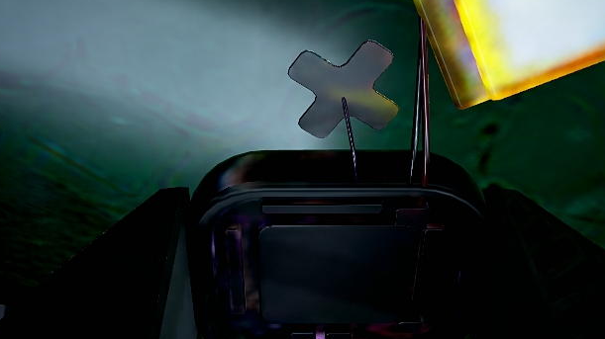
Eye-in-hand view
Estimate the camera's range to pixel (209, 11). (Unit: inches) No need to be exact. ~6in
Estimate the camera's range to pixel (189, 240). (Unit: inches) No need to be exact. ~4in
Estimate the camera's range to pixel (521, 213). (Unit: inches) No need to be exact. ~4in
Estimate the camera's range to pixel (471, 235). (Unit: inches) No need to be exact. ~4in
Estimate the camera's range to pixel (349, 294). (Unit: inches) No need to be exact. ~4in
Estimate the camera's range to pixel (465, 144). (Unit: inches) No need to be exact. ~7in
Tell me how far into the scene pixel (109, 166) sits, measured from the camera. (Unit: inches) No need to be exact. ~7in
